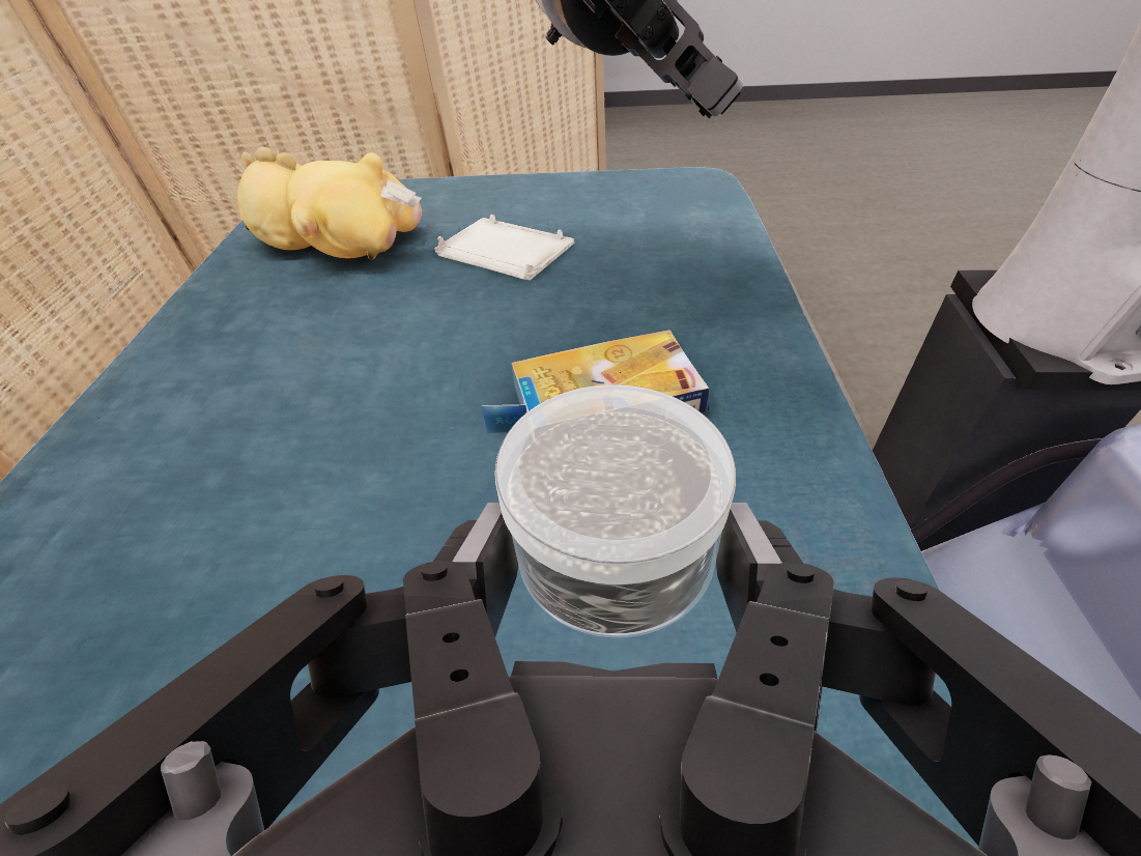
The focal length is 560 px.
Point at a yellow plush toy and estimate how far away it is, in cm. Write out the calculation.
Location: (296, 202)
Opposite edges: (327, 253), (331, 160)
Apparent size = sqrt((331 - 327)^2 + (253 - 160)^2) = 93 px
Real size: about 10.2 cm
Distance from the camera = focal length * real size / apparent size = 560 * 10.2 / 93 = 61.4 cm
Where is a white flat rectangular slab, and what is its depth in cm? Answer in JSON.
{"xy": [488, 248], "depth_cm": 68.9}
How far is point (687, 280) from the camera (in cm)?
63.5
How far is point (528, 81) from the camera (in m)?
1.084
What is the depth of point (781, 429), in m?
0.469
